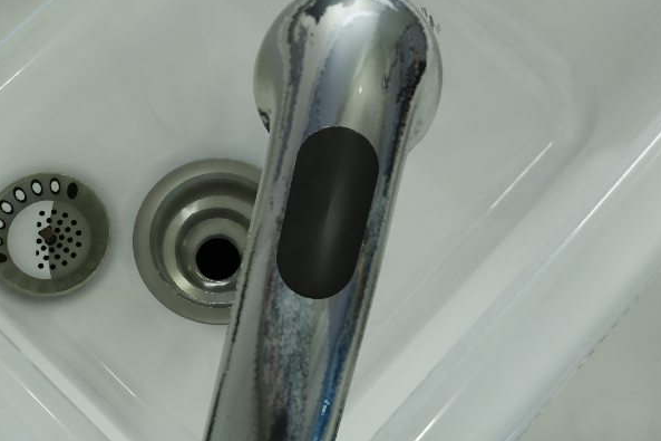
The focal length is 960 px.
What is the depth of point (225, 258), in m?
0.707
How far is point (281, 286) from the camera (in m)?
0.222
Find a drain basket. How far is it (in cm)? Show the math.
Pixel: (76, 246)
Opposite edges: (46, 171), (46, 296)
Size in the image = 296 - 171 = 125 px
Actual size ≈ 8.4 cm
Distance = focal length × actual size / size in the image = 960 × 8.4 / 125 = 64.5 cm
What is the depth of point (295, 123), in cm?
23.3
